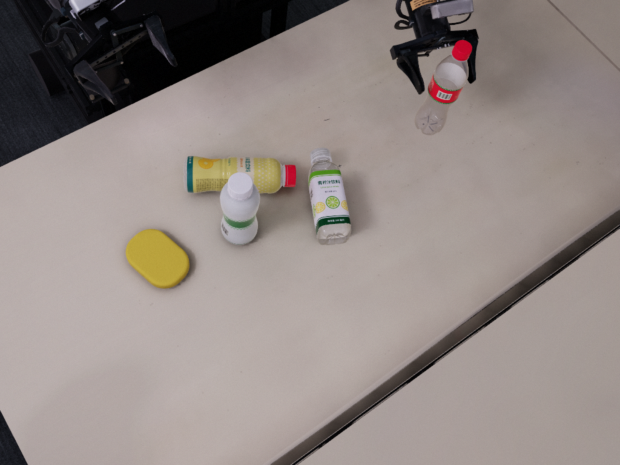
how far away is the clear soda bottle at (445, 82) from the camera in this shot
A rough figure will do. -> 1.17 metres
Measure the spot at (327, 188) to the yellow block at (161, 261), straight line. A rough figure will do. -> 0.31 metres
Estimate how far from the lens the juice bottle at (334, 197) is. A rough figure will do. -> 1.18 metres
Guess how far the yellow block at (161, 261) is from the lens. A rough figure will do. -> 1.14 metres
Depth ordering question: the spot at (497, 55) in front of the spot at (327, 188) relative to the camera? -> no
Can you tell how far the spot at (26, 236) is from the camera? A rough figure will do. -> 1.15 metres
